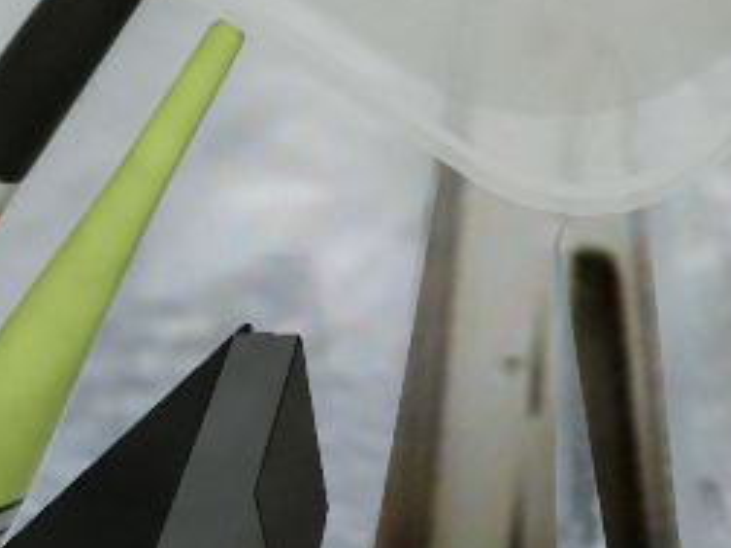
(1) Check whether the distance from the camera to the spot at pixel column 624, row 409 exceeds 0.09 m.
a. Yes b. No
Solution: a
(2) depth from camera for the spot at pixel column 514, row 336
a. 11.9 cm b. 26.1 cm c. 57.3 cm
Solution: a
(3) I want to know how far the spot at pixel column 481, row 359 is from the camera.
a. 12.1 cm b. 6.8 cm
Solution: a
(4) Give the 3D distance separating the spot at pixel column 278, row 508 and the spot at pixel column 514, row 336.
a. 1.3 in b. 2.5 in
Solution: a
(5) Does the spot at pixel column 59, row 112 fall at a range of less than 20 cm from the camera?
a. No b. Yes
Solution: b
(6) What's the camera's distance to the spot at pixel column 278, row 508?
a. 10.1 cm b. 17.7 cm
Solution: a
